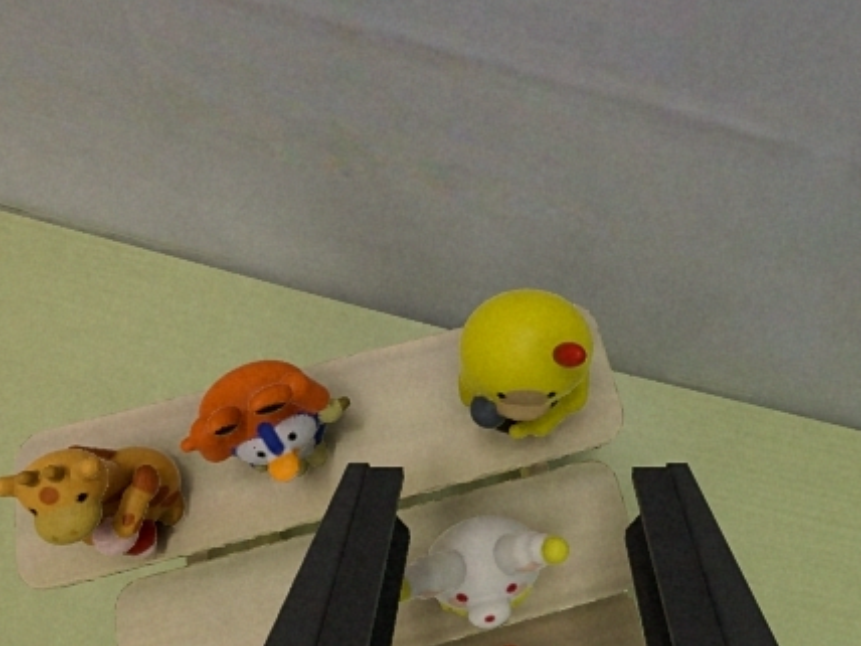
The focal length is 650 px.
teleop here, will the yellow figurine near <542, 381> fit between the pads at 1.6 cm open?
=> no
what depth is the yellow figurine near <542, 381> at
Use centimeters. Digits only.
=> 17.5
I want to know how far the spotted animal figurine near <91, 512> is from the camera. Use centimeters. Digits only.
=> 16.9
